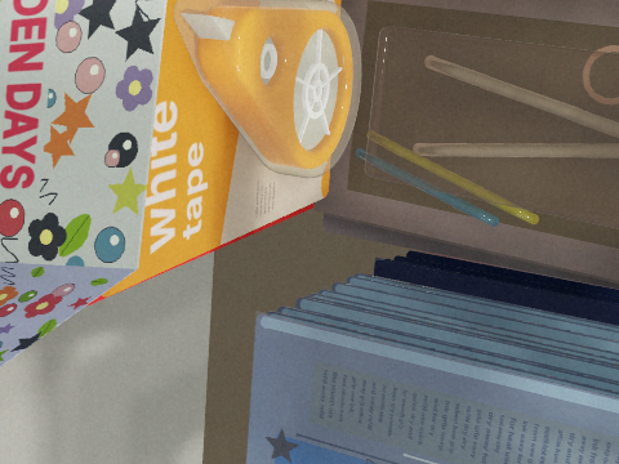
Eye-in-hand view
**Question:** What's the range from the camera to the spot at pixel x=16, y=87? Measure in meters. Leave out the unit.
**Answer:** 0.244

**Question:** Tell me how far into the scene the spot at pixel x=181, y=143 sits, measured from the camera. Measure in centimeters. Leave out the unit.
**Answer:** 30.3

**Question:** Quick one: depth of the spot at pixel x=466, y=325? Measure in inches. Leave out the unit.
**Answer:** 14.0

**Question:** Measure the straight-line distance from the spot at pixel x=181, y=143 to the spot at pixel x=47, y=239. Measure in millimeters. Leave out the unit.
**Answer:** 71

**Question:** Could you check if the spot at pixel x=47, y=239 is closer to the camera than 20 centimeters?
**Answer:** no

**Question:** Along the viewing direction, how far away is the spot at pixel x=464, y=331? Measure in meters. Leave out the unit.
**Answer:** 0.329

